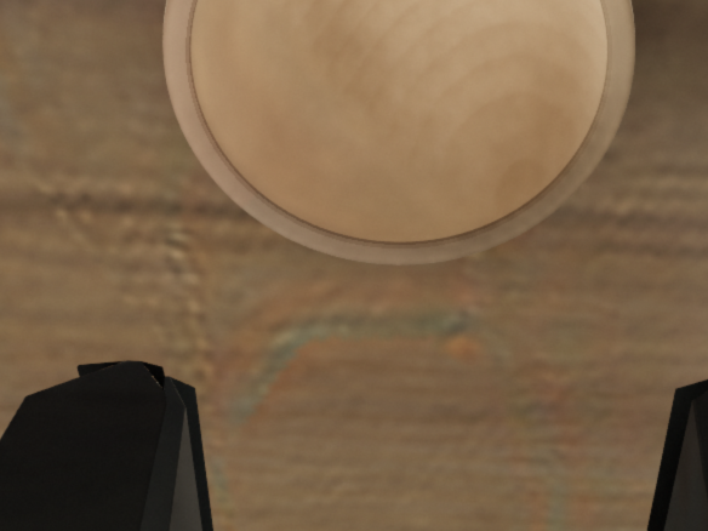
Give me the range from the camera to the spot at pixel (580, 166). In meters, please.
0.146 metres from the camera.
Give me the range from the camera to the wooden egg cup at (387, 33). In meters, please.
0.171 metres from the camera.
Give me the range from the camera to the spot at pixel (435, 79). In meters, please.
0.169 metres from the camera.
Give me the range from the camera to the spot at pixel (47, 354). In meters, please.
0.229 metres from the camera.
